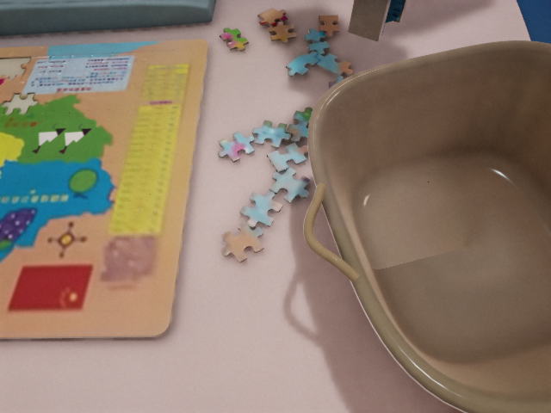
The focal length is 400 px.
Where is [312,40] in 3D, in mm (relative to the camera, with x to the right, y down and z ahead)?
(38, -169, 408)

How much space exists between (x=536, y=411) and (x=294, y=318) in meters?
0.142

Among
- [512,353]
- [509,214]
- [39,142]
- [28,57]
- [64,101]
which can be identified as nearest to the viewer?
[512,353]

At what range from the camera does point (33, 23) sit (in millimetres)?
429

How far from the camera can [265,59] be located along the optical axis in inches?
15.82

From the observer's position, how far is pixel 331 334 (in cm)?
26.0

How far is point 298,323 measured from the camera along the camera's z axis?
0.265 metres

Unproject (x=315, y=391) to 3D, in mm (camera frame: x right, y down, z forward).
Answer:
(24, 112, 243)

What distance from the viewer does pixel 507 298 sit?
0.263 meters

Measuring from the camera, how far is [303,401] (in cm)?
24.1

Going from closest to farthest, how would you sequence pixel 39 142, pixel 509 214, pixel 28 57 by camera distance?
pixel 509 214
pixel 39 142
pixel 28 57

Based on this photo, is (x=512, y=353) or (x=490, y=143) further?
(x=490, y=143)

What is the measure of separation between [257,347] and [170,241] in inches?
3.90

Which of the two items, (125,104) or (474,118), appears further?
(125,104)

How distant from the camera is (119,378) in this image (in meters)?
0.253

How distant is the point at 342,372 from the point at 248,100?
0.809 feet

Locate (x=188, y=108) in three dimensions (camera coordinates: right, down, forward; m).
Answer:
(-0.079, -0.088, 0.363)

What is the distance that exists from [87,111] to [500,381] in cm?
37.2

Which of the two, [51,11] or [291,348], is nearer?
[291,348]

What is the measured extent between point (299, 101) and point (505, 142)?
0.172 meters

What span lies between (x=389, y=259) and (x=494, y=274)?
0.227 feet

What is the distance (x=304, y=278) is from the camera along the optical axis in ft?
0.921

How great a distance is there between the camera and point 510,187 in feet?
1.003
